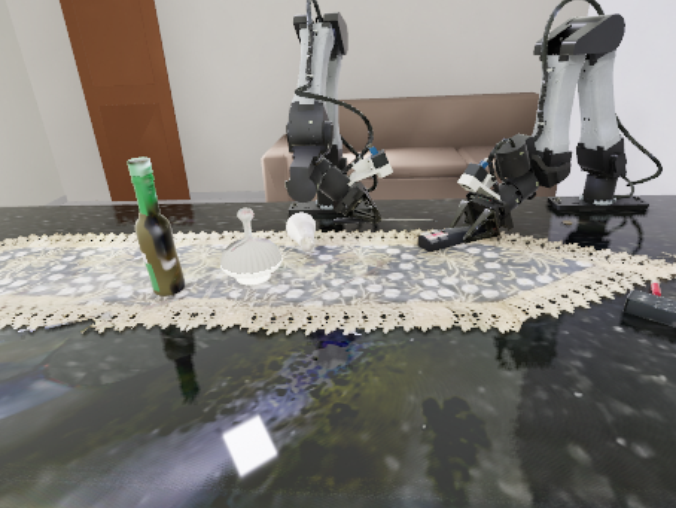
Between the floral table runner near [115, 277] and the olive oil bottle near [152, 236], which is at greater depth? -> I think the floral table runner.
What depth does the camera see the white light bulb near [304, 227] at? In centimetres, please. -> Maybe 88.4 centimetres.
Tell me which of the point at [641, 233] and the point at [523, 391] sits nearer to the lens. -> The point at [523, 391] is nearer the lens.
